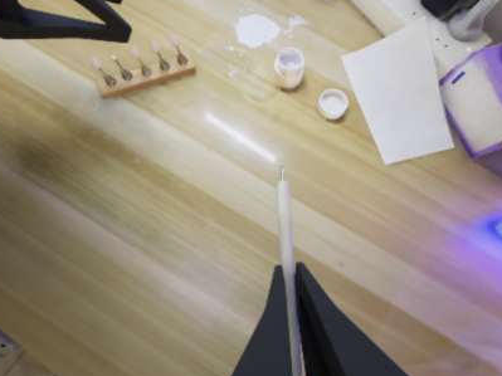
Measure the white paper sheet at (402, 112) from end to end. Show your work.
Real size ~ 15.0 cm
Endpoints: (383, 38), (414, 156)
Size in the image = sqrt((414 - 383)**2 + (156 - 38)**2) = 122 px
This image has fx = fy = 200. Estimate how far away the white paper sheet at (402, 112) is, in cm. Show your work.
Distance = focal length * real size / size in the image = 200 * 15.0 / 122 = 24.6 cm
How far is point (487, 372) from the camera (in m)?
0.196
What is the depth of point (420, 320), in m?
0.203
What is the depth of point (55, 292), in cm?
19.4
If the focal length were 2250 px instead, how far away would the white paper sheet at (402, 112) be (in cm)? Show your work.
Distance = focal length * real size / size in the image = 2250 * 15.0 / 122 = 276.6 cm
